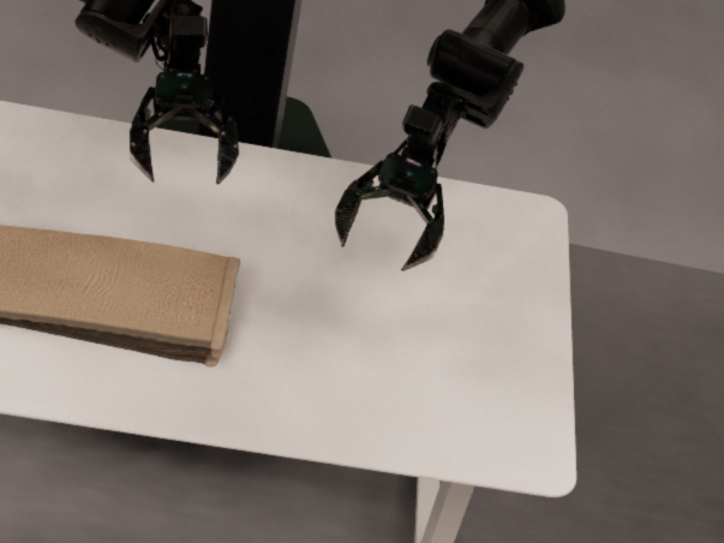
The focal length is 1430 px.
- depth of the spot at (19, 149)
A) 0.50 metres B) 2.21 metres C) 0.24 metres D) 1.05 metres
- B
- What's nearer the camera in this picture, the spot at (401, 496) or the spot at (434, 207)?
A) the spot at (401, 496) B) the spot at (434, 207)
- B
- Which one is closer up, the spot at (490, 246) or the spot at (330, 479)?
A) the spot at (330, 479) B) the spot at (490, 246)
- B
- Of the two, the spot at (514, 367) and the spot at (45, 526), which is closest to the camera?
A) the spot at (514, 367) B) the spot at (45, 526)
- A
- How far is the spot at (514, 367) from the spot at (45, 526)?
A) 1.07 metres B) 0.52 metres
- A
